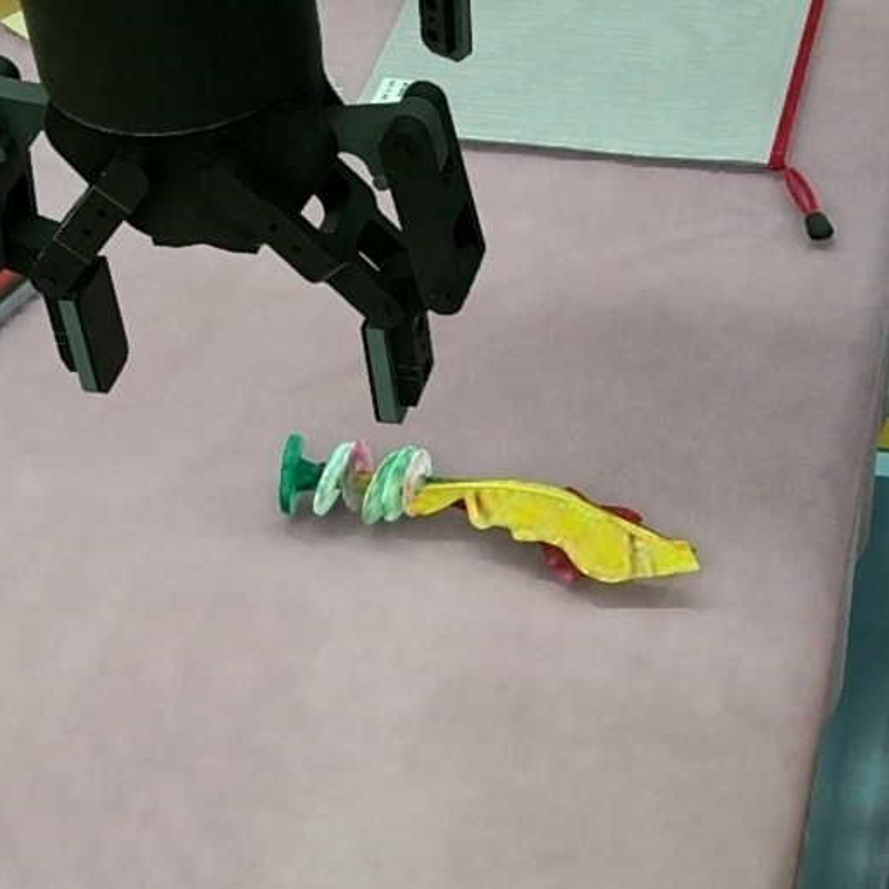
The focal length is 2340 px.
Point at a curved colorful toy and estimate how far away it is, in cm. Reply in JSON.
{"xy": [552, 517], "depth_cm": 104.2}
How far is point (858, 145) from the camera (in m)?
1.275
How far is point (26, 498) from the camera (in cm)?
112.0
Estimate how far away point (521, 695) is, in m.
0.999
